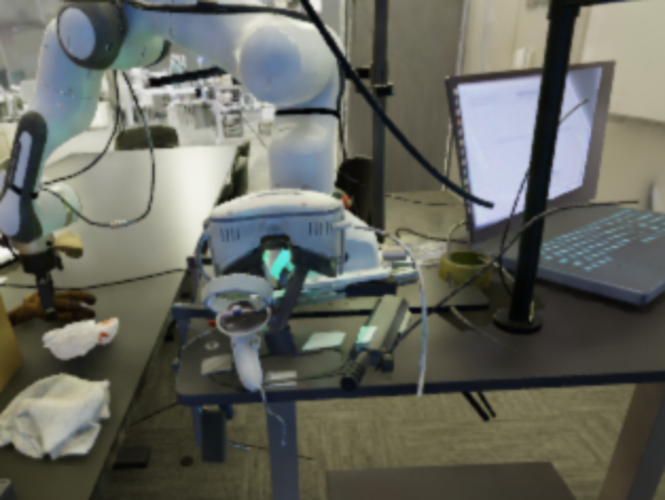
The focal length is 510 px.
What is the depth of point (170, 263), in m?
1.573
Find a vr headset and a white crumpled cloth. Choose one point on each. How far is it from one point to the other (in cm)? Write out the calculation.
Vr headset: at (259, 217), depth ≈ 65.4 cm
White crumpled cloth: at (66, 420), depth ≈ 83.6 cm
Difference in the image plane ≈ 43.6 cm
Depth difference = 83.6 - 65.4 = 18.2 cm
Straight-line distance = √(difference in the image plane² + depth difference²) = √(43.6² + 18.2²) = 47.2 cm
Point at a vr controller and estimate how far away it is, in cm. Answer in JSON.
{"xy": [236, 325], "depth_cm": 66.4}
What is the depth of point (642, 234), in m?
1.028
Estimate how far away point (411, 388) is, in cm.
67.0
